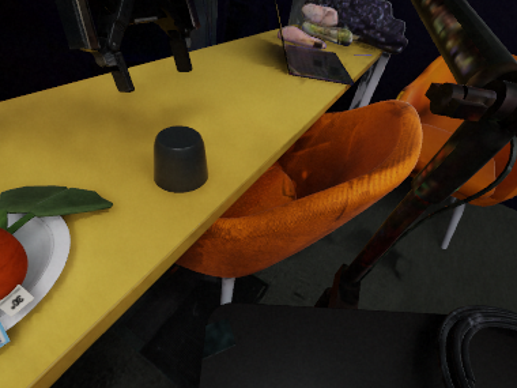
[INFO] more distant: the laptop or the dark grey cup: laptop
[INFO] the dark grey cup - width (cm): 7
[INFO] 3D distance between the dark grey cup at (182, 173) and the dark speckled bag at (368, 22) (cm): 114
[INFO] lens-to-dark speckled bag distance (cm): 111
